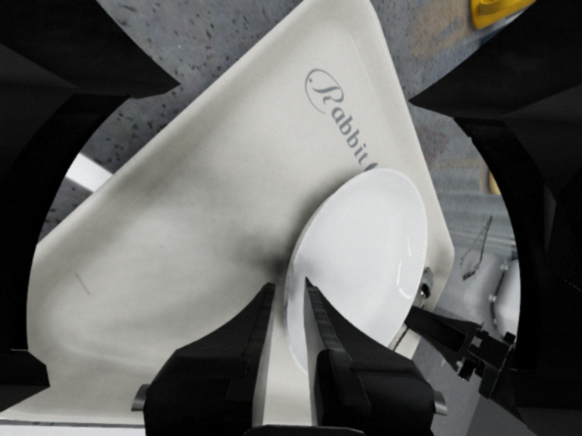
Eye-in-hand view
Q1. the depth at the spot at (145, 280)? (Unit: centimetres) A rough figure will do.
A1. 9 cm

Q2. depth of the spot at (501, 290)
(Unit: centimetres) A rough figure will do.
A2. 61 cm

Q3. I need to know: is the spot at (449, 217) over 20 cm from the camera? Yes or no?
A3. yes

